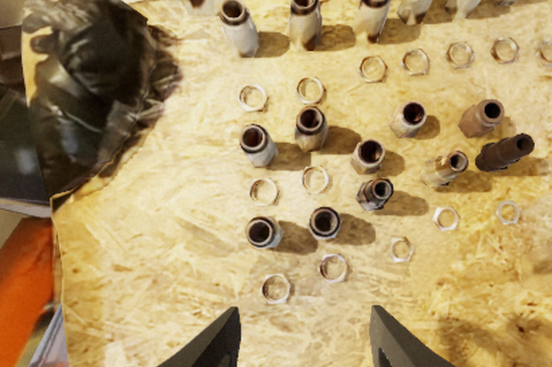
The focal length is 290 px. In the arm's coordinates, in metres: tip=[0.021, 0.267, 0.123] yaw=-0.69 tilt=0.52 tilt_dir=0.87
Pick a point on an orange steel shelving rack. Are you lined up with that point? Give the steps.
Orange steel shelving rack: pixel (16, 307)
Spot straight below the gripper: (305, 273)
Error right in the image ≈ -0.218 m
Error up in the image ≈ -0.020 m
Image right, in the arm's axes = (cos(yaw), sin(yaw)) = (cos(-0.69), sin(-0.69)) = (0.771, -0.637)
Image up, in the arm's axes = (-sin(yaw), cos(yaw)) = (0.637, 0.771)
Move = error right × image right + error up × image up = -0.218 × (0.771, -0.637) + (-0.020) × (0.637, 0.771) = (-0.181, 0.123) m
Goal = tip + move = (0.021, 0.267) + (-0.181, 0.123) = (-0.160, 0.390) m
Distance to move = √((-0.181)² + 0.123²) = 0.219 m
Lined up (within 0.02 m)? 0.219 ≥ 0.02, so no
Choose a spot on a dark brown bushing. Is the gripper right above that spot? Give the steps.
Dark brown bushing: pixel (497, 157)
Spot straight below the gripper: (305, 273)
Error right in the image ≈ 0.161 m
Error up in the image ≈ 0.100 m
Image right, in the arm's axes = (cos(yaw), sin(yaw)) = (cos(-0.69), sin(-0.69)) = (0.771, -0.637)
Image up, in the arm's axes = (-sin(yaw), cos(yaw)) = (0.637, 0.771)
Move = error right × image right + error up × image up = 0.161 × (0.771, -0.637) + 0.100 × (0.637, 0.771) = (0.188, -0.025) m
Goal = tip + move = (0.021, 0.267) + (0.188, -0.025) = (0.209, 0.242) m
Distance to move = √(0.188² + (-0.025)²) = 0.190 m
Lined up (within 0.02 m)? 0.190 ≥ 0.02, so no
